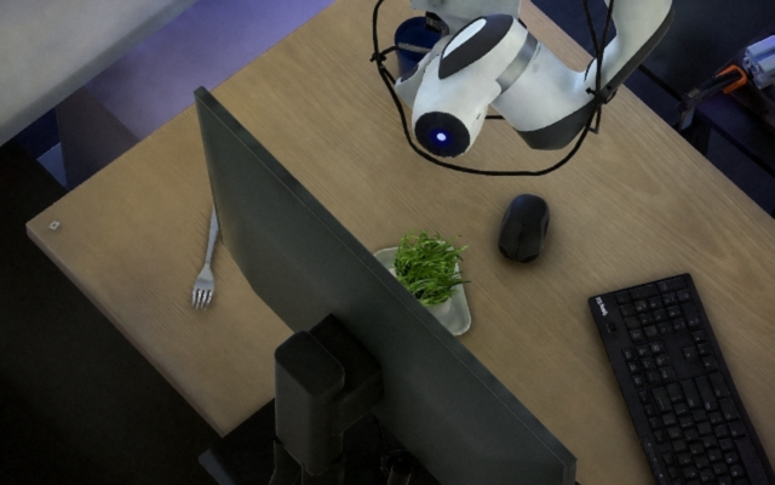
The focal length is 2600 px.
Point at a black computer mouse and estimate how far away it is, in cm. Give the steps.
Pixel: (518, 230)
Edges: (501, 222), (546, 233)
Size in the image = sqrt((546 - 501)^2 + (233 - 222)^2) = 46 px
Actual size ≈ 6.0 cm
Distance from the camera = focal length * actual size / size in the image = 2600 * 6.0 / 46 = 339.1 cm
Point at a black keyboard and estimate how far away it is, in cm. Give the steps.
Pixel: (669, 405)
Edges: (628, 411), (729, 372)
Size in the image = sqrt((729 - 628)^2 + (411 - 372)^2) = 108 px
Actual size ≈ 14.2 cm
Distance from the camera = focal length * actual size / size in the image = 2600 * 14.2 / 108 = 341.9 cm
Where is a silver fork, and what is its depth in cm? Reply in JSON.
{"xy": [207, 284], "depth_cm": 335.8}
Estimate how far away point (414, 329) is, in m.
2.805
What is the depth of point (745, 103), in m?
3.489
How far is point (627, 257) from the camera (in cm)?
339.6
